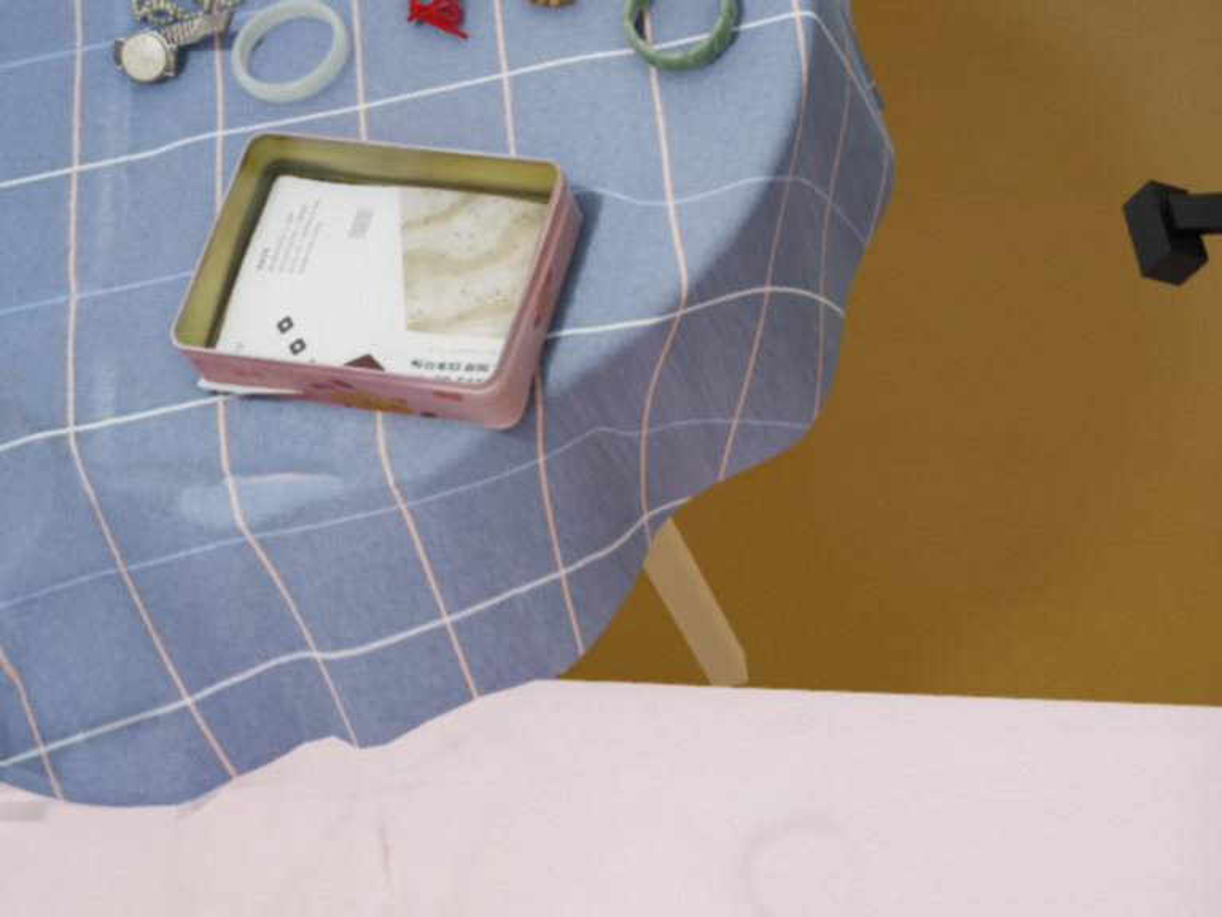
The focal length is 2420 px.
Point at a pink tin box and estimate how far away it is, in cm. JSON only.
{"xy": [546, 273], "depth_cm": 138.2}
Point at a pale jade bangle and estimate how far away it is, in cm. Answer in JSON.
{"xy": [307, 85], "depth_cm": 149.4}
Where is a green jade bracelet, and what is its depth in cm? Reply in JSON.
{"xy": [669, 59], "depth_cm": 145.0}
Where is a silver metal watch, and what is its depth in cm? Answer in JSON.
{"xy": [151, 64], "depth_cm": 152.4}
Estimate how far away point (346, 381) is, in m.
1.363
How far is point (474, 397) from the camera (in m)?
1.342
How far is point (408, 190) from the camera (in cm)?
145.3
